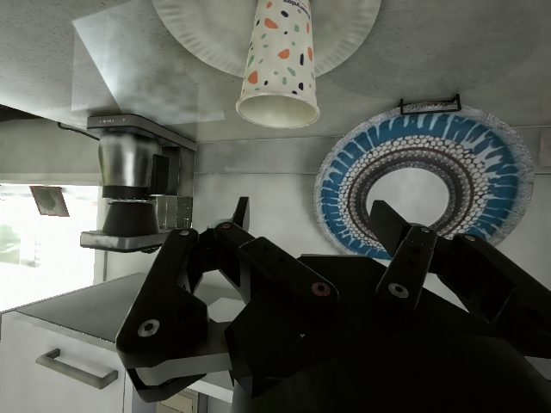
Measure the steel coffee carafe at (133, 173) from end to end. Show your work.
True span ≈ 17.8 cm
Edges: (133, 133), (133, 201)
Span in the image = 201 − 133 = 68 px
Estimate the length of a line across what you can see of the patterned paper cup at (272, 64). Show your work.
True span ≈ 6.7 cm
Edges: (246, 64), (314, 64)
Span in the image = 314 − 246 = 68 px
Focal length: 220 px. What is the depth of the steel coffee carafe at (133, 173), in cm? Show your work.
Distance = focal length × true span / span in the image = 220 × 17.8 / 68 = 57.6 cm
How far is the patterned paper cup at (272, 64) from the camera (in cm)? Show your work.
Distance = focal length × true span / span in the image = 220 × 6.7 / 68 = 21.7 cm
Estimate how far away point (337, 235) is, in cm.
62.6
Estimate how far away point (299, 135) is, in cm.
65.7
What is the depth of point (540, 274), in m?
0.52
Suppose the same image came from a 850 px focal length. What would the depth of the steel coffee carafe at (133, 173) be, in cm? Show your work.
Distance = focal length × true span / span in the image = 850 × 17.8 / 68 = 222.5 cm
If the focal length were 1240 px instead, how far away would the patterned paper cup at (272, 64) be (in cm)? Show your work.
Distance = focal length × true span / span in the image = 1240 × 6.7 / 68 = 122.2 cm
